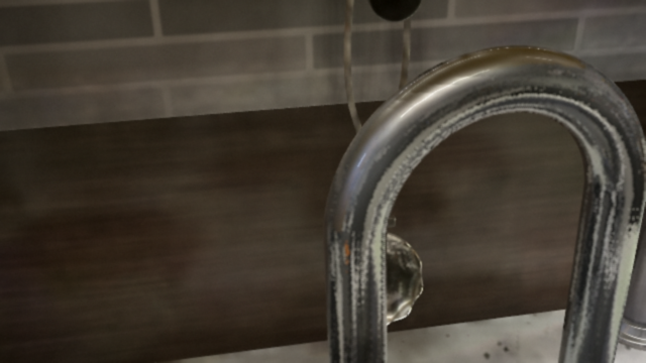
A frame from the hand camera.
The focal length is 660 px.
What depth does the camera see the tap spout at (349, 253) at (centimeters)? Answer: Approximately 15.8 cm.
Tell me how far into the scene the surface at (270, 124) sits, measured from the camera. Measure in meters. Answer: Approximately 0.293 m.
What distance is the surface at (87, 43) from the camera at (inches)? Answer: Approximately 9.4 in.
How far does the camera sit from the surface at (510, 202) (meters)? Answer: Approximately 0.335 m.
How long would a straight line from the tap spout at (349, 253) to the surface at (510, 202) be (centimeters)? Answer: Approximately 19.7 cm.
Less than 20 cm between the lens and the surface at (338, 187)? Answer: Yes.
